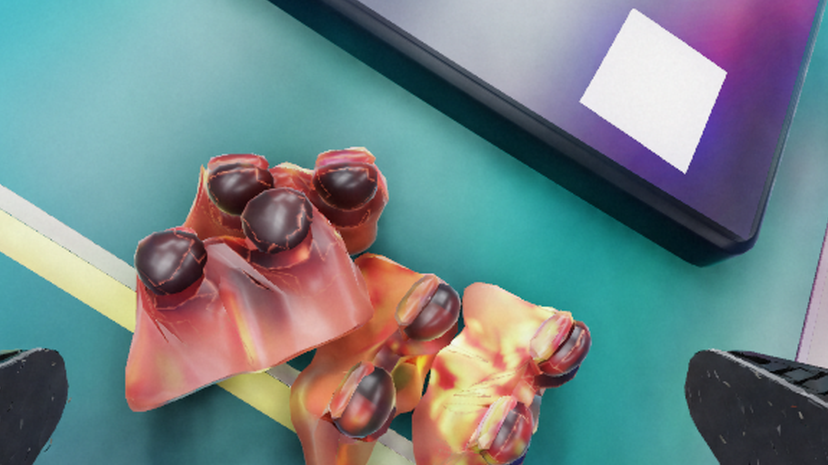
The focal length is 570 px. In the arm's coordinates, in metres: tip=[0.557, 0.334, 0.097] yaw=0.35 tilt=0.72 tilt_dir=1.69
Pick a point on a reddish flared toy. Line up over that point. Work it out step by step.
Reddish flared toy: at (241, 318)
Spot straight below the gripper: (327, 373)
Error right in the picture ≈ -0.027 m
Error up in the picture ≈ 0.012 m
Picture right, in the arm's axes = (cos(yaw), sin(yaw)) = (cos(0.35), sin(0.35)) = (0.939, 0.343)
Picture up, in the arm's axes = (-sin(yaw), cos(yaw)) = (-0.343, 0.939)
Move = error right × picture right + error up × picture up = -0.027 × (0.939, 0.343) + 0.012 × (-0.343, 0.939) = (-0.029, 0.002) m
Target = tip + move = (0.557, 0.334) + (-0.029, 0.002) = (0.528, 0.336) m
Distance to move = √((-0.029)² + 0.002²) = 0.029 m
Lined up already (within 0.02 m)? 0.029 ≥ 0.02, so no
